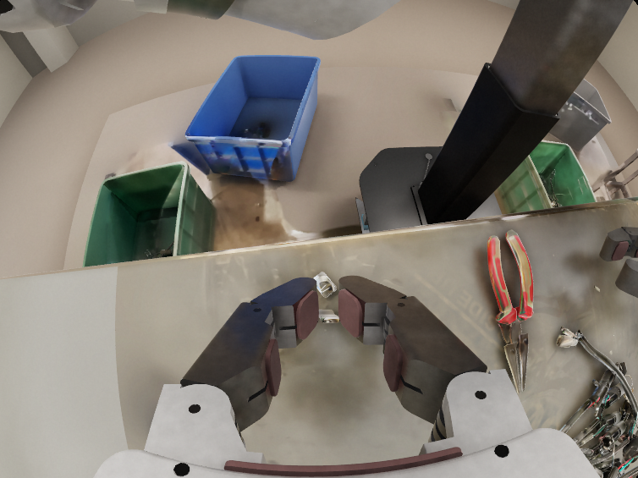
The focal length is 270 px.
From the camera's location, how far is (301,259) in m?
0.258

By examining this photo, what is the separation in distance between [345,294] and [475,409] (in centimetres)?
12.0

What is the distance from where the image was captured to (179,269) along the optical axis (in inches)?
10.05

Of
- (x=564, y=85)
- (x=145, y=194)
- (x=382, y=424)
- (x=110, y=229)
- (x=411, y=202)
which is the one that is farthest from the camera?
(x=145, y=194)

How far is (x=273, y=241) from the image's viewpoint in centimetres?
110.8

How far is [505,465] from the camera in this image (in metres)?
0.046

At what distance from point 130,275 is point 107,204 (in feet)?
3.199

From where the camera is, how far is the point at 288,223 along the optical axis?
113.5 cm

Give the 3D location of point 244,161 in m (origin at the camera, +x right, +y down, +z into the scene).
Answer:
(-0.314, -0.328, 1.092)

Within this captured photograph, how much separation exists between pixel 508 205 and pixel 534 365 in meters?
1.220

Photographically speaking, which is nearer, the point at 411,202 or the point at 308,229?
the point at 411,202

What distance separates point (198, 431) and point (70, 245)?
5.683ft

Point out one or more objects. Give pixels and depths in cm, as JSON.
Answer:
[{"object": "pliers", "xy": [527, 291], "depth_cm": 21.8}, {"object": "blue crate", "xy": [264, 91], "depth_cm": 136.9}]

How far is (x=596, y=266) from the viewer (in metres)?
0.246

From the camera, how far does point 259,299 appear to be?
174 mm

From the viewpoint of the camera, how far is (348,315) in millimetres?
185

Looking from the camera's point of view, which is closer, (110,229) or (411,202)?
(411,202)

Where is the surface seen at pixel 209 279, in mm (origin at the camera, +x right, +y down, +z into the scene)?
(-107, 40, 252)
